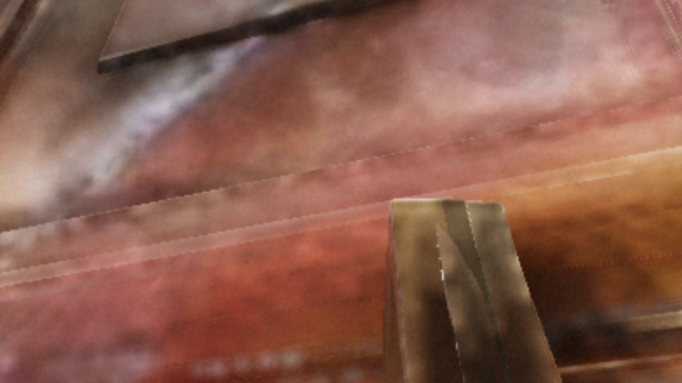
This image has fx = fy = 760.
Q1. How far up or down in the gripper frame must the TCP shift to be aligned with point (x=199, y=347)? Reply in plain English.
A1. In the gripper's frame, point (x=199, y=347) sits relative to its pointing line, up or down, at 0.021 m down.

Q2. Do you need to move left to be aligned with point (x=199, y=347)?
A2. yes

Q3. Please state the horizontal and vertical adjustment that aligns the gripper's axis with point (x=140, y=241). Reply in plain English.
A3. The in-plane displacement from the gripper axis to point (x=140, y=241) amounts to 0.042 m to the left and 0.025 m down.

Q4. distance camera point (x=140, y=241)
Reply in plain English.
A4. Looking through the camera, point (x=140, y=241) is about 0.124 m away.

